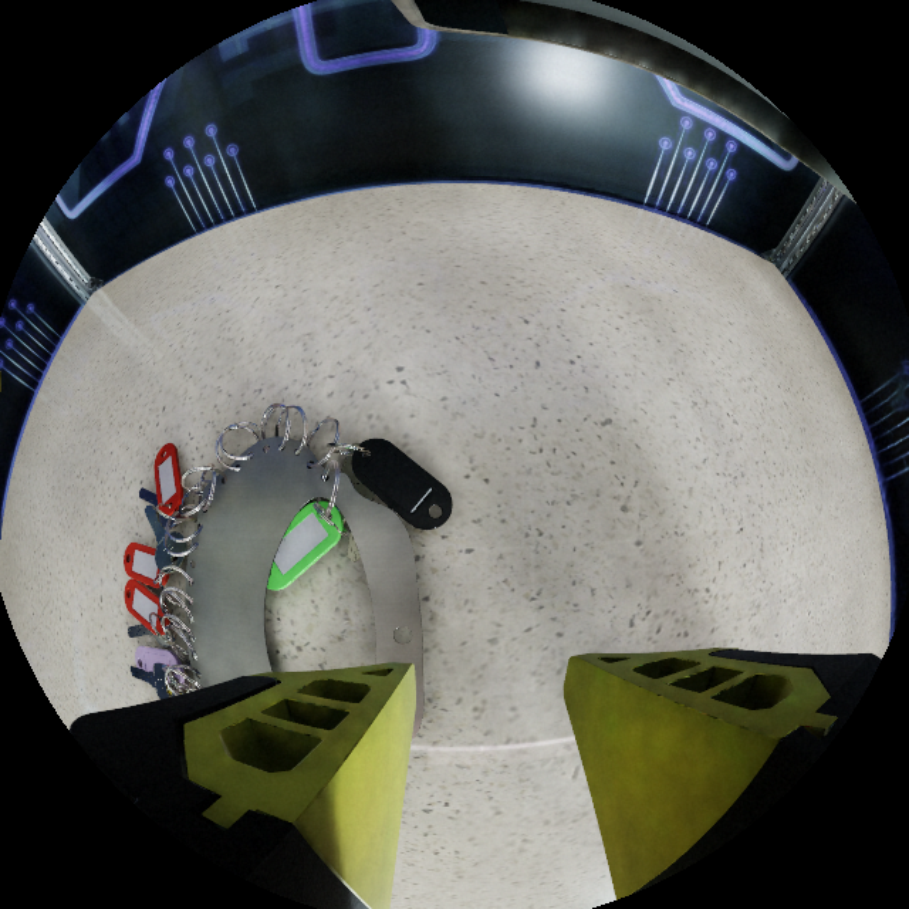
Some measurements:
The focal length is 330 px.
Question: How far apart sideways are the gripper tips and the metal key plate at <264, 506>, and in what direction? (Unit: millimetres)
Answer: 94 millimetres left, roughly.

Question: In the end effector's frame, what displacement reaches the point at <497, 729>? (Unit: millimetres)
Answer: Travel 9 millimetres right, 58 millimetres down and 35 millimetres forward.

Question: Compute the distance along the gripper's forward axis from the finger tips to the metal key plate. (Unit: millimetres)
Answer: Close to 62 millimetres.

Question: Could you tell me how far to the left or right the point at <590, 391> is from the fingers? (Unit: millimetres)
Answer: Just about 62 millimetres right.

